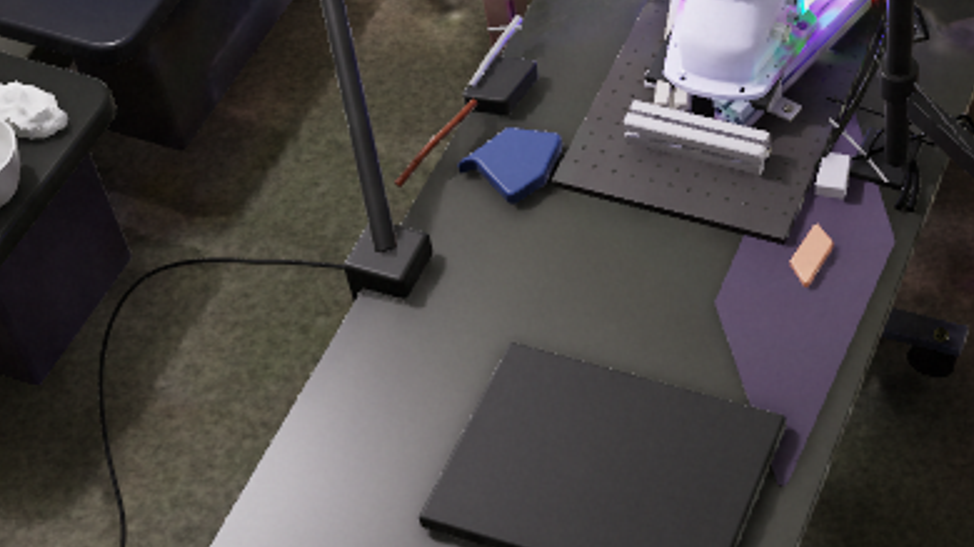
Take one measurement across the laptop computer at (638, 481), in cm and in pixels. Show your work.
Real size ~ 34.2 cm
Edges: (462, 430), (749, 514)
Size in pixels = sqrt((749 - 462)**2 + (514 - 430)**2) = 299 px
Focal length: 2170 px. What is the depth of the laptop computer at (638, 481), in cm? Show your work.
Distance = focal length * real size / size in pixels = 2170 * 34.2 / 299 = 248.2 cm
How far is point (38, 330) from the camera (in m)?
3.348
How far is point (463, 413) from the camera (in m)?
2.474
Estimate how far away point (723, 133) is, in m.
2.690
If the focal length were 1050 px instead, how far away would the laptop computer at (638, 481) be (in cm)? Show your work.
Distance = focal length * real size / size in pixels = 1050 * 34.2 / 299 = 120.1 cm
